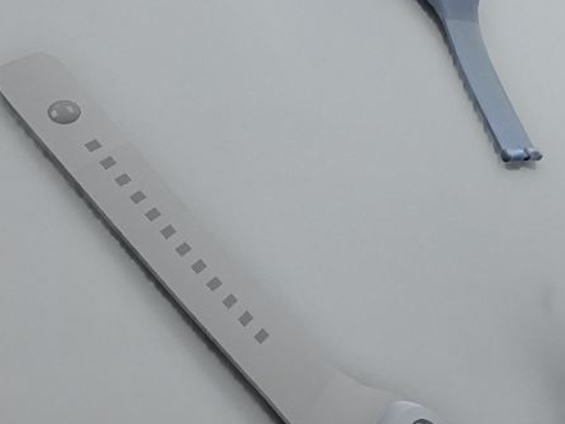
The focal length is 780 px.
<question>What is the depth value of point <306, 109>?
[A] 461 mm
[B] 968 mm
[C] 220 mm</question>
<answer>[C] 220 mm</answer>
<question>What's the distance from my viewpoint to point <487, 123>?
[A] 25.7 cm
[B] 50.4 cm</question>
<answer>[A] 25.7 cm</answer>
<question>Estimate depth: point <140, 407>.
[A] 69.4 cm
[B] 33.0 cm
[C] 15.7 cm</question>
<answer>[C] 15.7 cm</answer>
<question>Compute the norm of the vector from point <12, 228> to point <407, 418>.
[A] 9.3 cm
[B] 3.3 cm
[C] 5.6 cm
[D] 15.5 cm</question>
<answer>[A] 9.3 cm</answer>
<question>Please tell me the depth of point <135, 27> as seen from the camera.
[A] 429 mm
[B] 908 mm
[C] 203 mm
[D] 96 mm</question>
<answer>[C] 203 mm</answer>
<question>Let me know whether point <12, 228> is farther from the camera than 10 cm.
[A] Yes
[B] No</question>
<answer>[A] Yes</answer>
